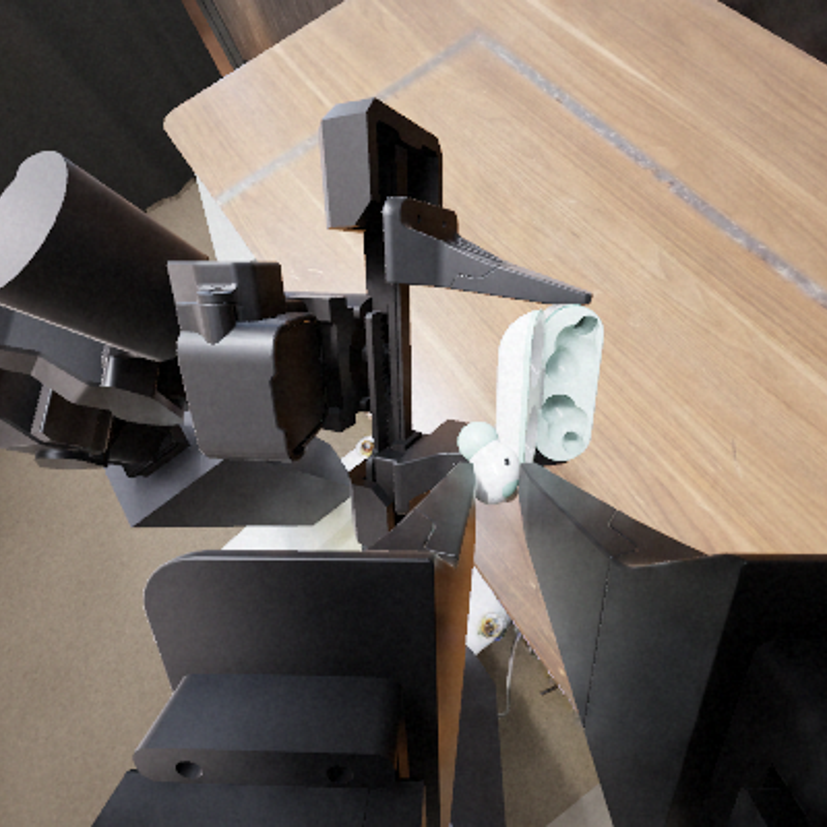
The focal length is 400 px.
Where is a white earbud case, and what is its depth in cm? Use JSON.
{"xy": [536, 354], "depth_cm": 14.6}
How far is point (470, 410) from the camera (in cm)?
44.5
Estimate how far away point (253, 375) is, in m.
0.12
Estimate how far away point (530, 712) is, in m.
1.10
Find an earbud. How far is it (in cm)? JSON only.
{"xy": [484, 443], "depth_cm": 10.7}
